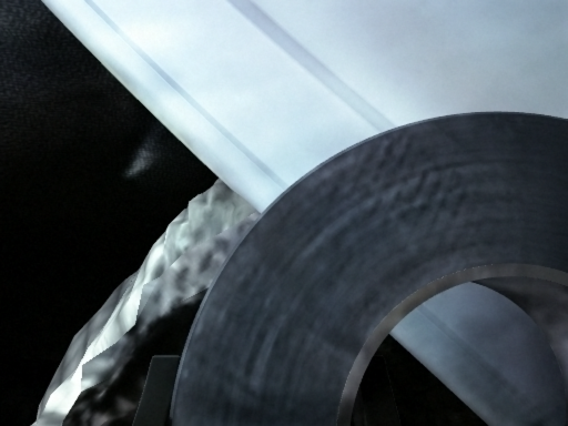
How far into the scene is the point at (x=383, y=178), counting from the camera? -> 12.7 centimeters, roughly.
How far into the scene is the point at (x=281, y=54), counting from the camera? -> 22.9 centimeters, roughly.
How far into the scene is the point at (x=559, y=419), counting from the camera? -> 19.2 centimeters, roughly.
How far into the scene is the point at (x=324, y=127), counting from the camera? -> 22.1 centimeters, roughly.
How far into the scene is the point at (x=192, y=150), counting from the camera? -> 23.8 centimeters, roughly.
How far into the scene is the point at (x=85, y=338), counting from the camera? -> 24.5 centimeters, roughly.
